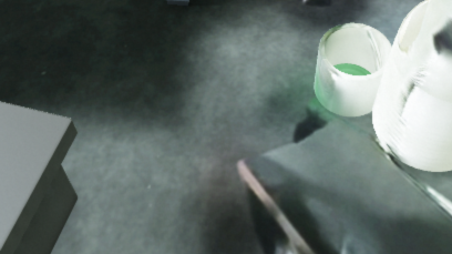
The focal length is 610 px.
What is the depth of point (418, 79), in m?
0.759
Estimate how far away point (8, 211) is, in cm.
65.4
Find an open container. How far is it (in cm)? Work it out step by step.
Location: (347, 69)
Endpoints: (334, 113), (362, 24)
Apparent size = sqrt((362 - 334)^2 + (113 - 24)^2) = 93 px
Physical size: about 14.6 cm
Distance = focal length * physical size / apparent size = 610 * 14.6 / 93 = 95.8 cm
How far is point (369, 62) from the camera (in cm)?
100.5
